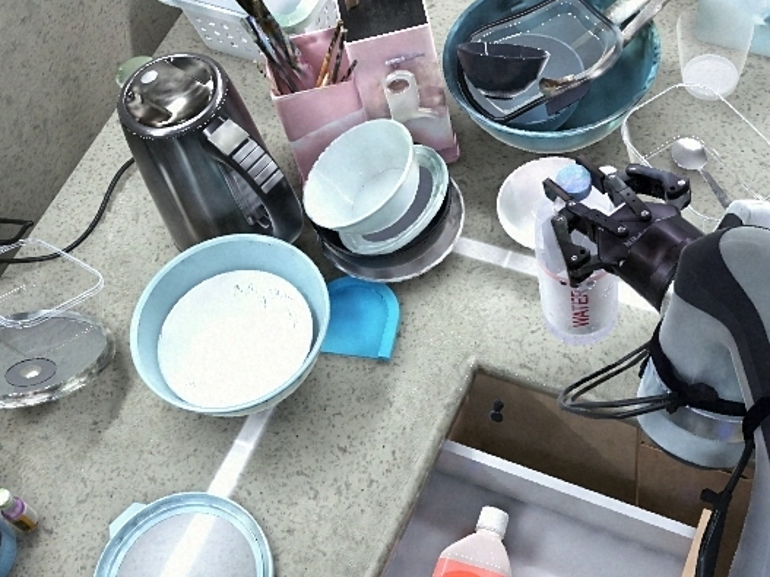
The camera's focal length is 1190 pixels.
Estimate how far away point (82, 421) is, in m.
1.350
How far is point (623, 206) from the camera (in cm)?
103.0
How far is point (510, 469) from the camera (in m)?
1.307
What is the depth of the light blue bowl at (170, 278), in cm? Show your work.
Actual size: about 21.9 cm
Edge pixels: (131, 325), (328, 325)
Size in pixels = 328 - 131 = 197 px
Distance from the camera = focal length * actual size / size in pixels = 1190 * 21.9 / 197 = 132.3 cm
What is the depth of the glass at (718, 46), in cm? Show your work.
Actual size: about 9.4 cm
Edge pixels: (676, 33), (746, 56)
Size in pixels = sqrt((746 - 676)^2 + (56 - 33)^2) = 74 px
Distance from the camera = focal length * actual size / size in pixels = 1190 * 9.4 / 74 = 151.2 cm
